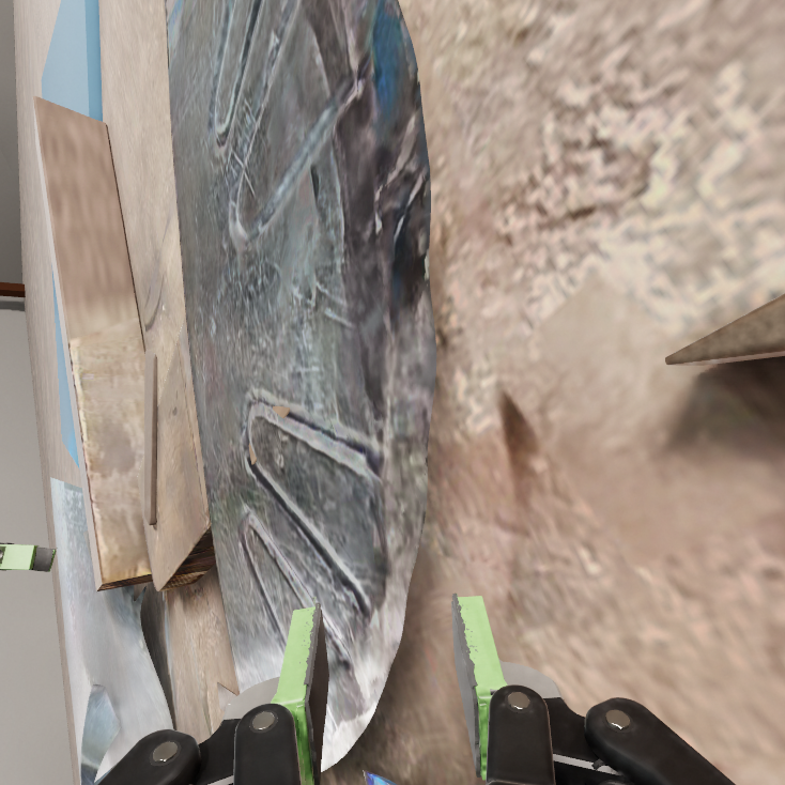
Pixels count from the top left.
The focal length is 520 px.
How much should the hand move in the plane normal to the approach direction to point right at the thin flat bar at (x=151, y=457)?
left 223 mm and down 63 mm
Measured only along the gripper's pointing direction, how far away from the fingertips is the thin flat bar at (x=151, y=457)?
351 mm
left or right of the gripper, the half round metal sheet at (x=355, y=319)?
left
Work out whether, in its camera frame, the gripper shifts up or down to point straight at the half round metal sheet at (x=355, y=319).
up
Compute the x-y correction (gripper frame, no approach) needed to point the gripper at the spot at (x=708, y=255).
right 84 mm and up 105 mm
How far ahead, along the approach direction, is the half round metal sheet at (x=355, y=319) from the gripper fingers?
78 mm
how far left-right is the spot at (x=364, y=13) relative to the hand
left 7 mm
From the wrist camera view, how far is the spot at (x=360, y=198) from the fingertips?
153 mm
